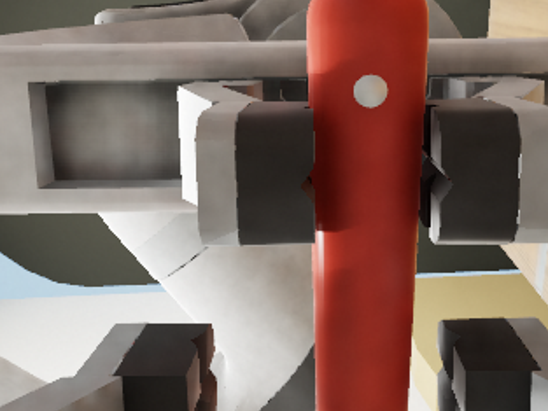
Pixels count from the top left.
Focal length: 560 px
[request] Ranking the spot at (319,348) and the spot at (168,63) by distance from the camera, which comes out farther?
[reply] The spot at (168,63).
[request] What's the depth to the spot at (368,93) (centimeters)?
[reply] 7.0 centimeters.
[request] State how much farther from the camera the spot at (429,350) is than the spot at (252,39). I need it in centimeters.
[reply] 144.3 centimeters.
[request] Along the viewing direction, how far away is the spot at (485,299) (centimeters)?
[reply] 183.3 centimeters.
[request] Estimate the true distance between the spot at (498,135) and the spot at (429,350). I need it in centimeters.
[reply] 166.4 centimeters.
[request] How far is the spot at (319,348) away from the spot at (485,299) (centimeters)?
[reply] 189.7 centimeters.
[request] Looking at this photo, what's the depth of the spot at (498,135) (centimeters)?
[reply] 6.5 centimeters.
